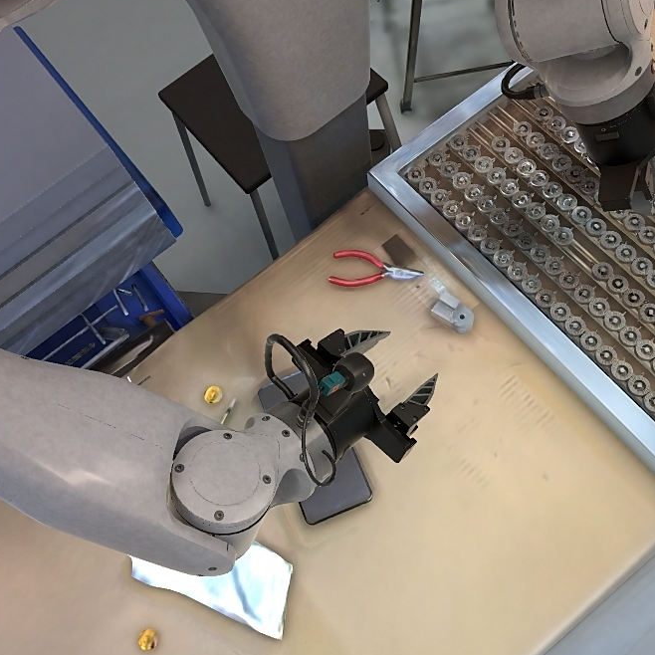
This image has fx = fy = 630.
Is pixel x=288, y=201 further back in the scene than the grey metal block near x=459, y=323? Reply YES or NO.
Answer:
YES.
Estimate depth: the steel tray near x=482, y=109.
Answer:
Approximately 795 millimeters.
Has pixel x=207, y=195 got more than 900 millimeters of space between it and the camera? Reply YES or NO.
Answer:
YES.
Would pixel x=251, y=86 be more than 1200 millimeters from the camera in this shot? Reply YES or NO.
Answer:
NO.
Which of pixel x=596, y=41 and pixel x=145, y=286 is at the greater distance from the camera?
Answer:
Pixel x=145, y=286.
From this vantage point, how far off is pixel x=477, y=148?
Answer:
Approximately 786 millimeters.
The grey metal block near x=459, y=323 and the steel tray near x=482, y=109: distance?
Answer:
Approximately 282 millimeters.
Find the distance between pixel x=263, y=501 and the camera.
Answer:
Approximately 451 millimeters.
